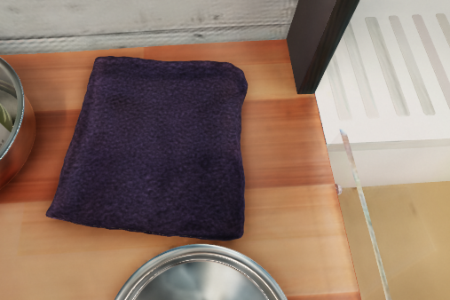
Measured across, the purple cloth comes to 10.0 cm.
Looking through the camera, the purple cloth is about 18.2 cm away.
